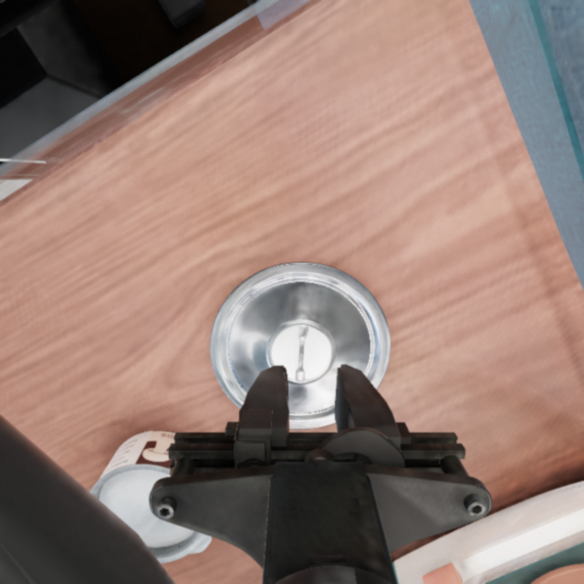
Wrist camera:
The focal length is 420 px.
The surface at 319,239 has a depth from the camera of 8.7 inches.
The surface at 540,224 has a depth from the camera of 8.6 inches.
The surface at 314,79 has a depth from the camera of 7.9 inches.
The surface at 271,286 has a depth from the camera of 8.9 inches.
The surface at 322,149 has a depth from the camera of 8.2 inches.
The surface at 49,0 has a depth from the camera of 10.0 inches.
The direct distance between the surface at 49,0 and the surface at 314,79 works out to 7.2 inches.
The camera sees the surface at 450,80 at a depth of 7.9 inches.
